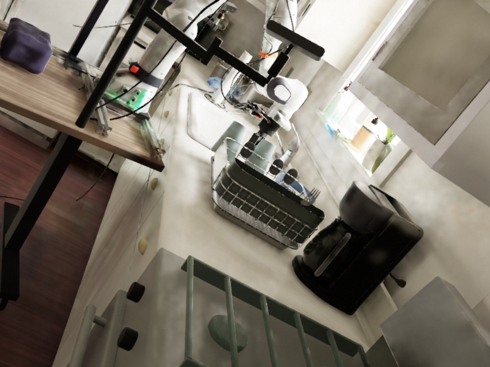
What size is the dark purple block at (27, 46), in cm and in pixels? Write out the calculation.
True size ≈ 16.0 cm
Edges: (3, 35), (50, 57)
Size in pixels = √((50 - 3)² + (57 - 35)²) = 52 px
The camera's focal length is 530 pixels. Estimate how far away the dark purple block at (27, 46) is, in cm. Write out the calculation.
Distance = focal length · true size / size in pixels = 530 · 16.0 / 52 = 163.1 cm
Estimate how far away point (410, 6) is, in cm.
148.1
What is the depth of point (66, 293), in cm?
226.7
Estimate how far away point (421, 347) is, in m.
1.123
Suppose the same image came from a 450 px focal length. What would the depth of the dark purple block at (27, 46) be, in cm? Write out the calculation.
Distance = focal length · true size / size in pixels = 450 · 16.0 / 52 = 138.5 cm
